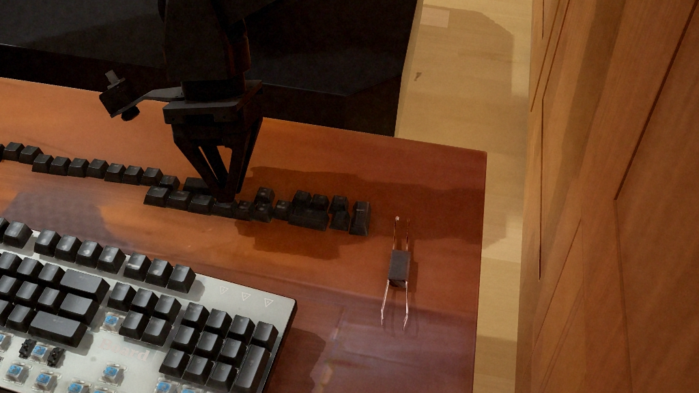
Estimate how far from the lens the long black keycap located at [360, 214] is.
71.0 centimeters, roughly.

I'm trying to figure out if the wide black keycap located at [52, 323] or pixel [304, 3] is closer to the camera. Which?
It looks like the wide black keycap located at [52, 323] is nearer.

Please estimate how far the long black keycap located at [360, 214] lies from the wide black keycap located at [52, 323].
roughly 28.8 centimeters

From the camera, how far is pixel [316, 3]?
Approximately 104.5 centimeters.

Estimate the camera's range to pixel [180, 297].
60.1 centimeters.

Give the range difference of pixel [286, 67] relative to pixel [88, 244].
32.5 centimeters farther.

